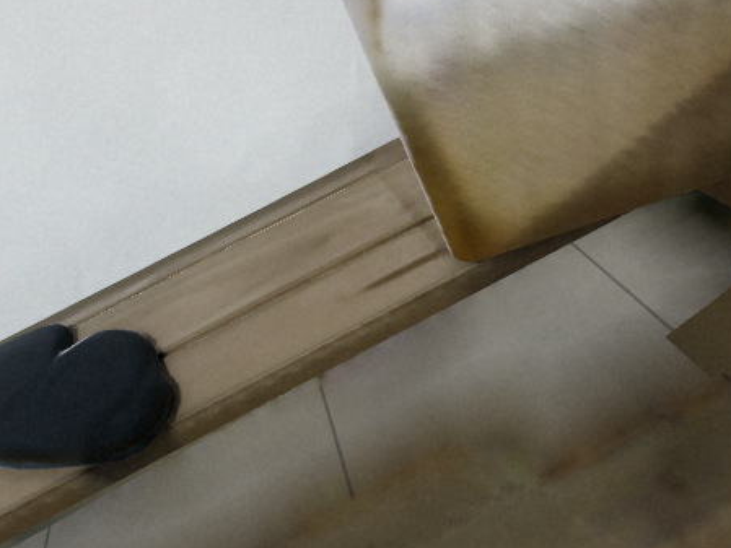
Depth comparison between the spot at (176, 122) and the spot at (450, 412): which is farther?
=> the spot at (450, 412)
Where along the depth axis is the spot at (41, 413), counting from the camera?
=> about 13.8 inches
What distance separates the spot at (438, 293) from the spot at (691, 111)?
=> about 6.7 inches
